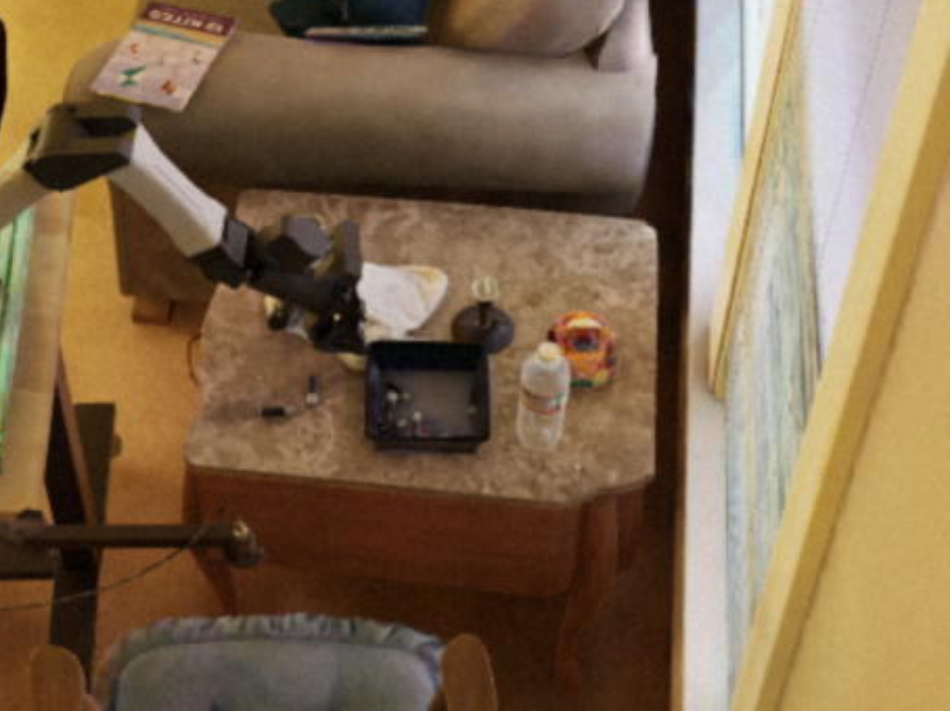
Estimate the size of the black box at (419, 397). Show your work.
Actual span ≈ 17.3 cm
Edge pixels: (364, 397), (489, 397)
Span in pixels = 489 - 364 = 125 px
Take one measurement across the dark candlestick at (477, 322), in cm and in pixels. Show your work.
Actual span ≈ 9.2 cm
Edge pixels: (457, 313), (514, 338)
Span in pixels = √((514 - 457)² + (338 - 313)²) = 62 px
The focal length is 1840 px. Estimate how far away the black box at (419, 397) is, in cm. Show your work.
Distance from the camera = focal length · actual span / span in pixels = 1840 · 17.3 / 125 = 254.7 cm
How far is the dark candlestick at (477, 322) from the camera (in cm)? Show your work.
Distance from the camera = focal length · actual span / span in pixels = 1840 · 9.2 / 62 = 273.0 cm
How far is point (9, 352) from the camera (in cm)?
243.6
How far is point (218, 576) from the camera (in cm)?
280.5
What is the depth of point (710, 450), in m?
2.579
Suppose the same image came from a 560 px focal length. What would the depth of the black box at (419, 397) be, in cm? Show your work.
Distance from the camera = focal length · actual span / span in pixels = 560 · 17.3 / 125 = 77.5 cm
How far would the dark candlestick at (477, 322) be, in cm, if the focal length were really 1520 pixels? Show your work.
Distance from the camera = focal length · actual span / span in pixels = 1520 · 9.2 / 62 = 225.5 cm
